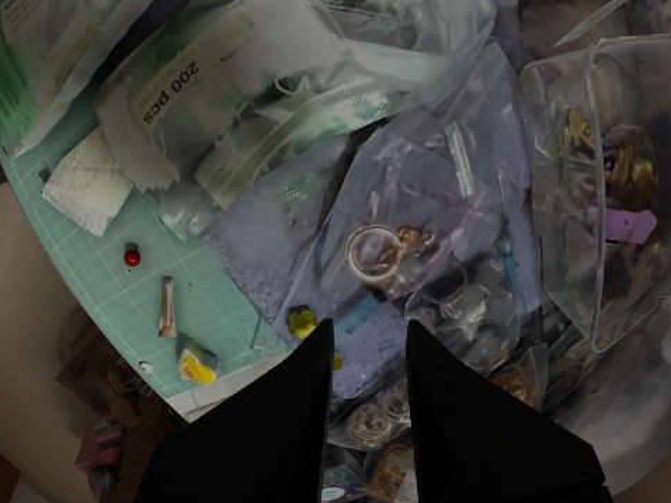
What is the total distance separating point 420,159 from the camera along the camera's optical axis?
16.5 centimetres

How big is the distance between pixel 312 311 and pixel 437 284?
79 mm

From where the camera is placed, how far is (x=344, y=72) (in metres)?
0.13

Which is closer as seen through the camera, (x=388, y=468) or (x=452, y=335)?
(x=452, y=335)

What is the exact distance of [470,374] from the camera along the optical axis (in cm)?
6.6

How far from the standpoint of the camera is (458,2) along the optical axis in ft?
0.42

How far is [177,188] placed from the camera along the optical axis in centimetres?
14.9

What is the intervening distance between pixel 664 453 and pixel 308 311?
381mm

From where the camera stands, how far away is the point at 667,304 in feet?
0.65

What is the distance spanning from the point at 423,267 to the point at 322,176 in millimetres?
77

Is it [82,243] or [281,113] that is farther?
[82,243]

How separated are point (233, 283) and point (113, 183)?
91mm

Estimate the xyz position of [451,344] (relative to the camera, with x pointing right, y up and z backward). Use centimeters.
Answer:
(7.4, -6.0, -20.2)

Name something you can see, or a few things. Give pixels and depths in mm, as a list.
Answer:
- clear zip bag (260, 90): 125 mm
- brownish tapered strip (169, 329): 196 mm

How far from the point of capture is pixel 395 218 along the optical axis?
178mm

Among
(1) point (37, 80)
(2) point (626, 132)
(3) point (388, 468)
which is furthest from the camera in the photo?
(3) point (388, 468)

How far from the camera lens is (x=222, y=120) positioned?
0.13 m

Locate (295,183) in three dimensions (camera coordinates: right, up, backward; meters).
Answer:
(-0.021, 0.036, -0.175)
